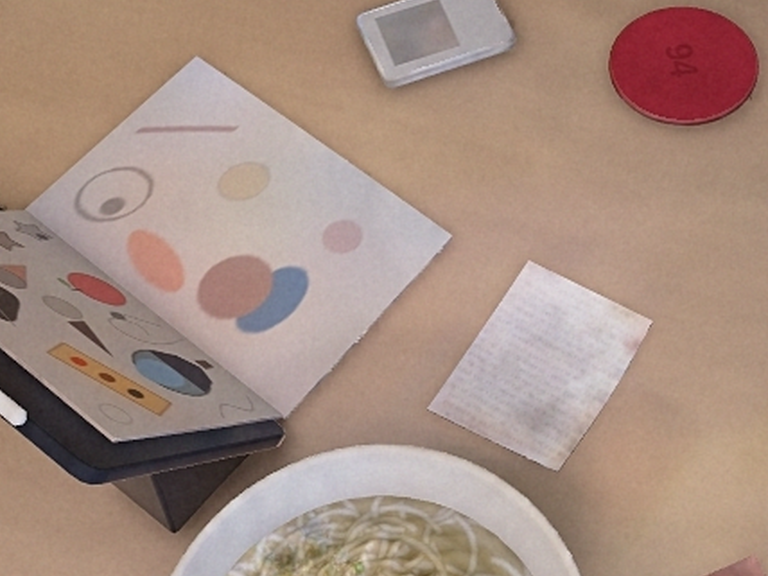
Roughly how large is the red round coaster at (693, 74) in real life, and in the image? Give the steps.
Physical size ≈ 9.2 cm
Edges: (608, 66), (759, 66)
Size in pixels = 759 − 608 = 151 px
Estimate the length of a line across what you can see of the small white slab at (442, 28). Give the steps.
Physical size ≈ 9.0 cm
Edges: (369, 53), (502, 9)
Size in pixels = √((502 − 369)² + (53 − 9)²) = 140 px
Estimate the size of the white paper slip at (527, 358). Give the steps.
Physical size ≈ 8.2 cm
Edges: (480, 331), (606, 403)
Size in pixels = √((606 − 480)² + (403 − 331)²) = 145 px
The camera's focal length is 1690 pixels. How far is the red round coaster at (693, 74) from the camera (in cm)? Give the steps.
Depth = focal length × physical size / size in pixels = 1690 × 9.2 / 151 = 103.0 cm
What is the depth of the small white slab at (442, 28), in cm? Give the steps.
Depth = focal length × physical size / size in pixels = 1690 × 9.0 / 140 = 108.6 cm
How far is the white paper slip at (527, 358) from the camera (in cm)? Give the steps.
Depth = focal length × physical size / size in pixels = 1690 × 8.2 / 145 = 95.6 cm
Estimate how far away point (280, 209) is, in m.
1.016
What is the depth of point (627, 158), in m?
1.019
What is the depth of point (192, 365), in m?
0.938
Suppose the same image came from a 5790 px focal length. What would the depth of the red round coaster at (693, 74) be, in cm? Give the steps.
Depth = focal length × physical size / size in pixels = 5790 × 9.2 / 151 = 352.8 cm
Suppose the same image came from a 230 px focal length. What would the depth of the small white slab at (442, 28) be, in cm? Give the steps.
Depth = focal length × physical size / size in pixels = 230 × 9.0 / 140 = 14.8 cm
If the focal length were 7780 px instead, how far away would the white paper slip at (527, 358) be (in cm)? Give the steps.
Depth = focal length × physical size / size in pixels = 7780 × 8.2 / 145 = 440.0 cm
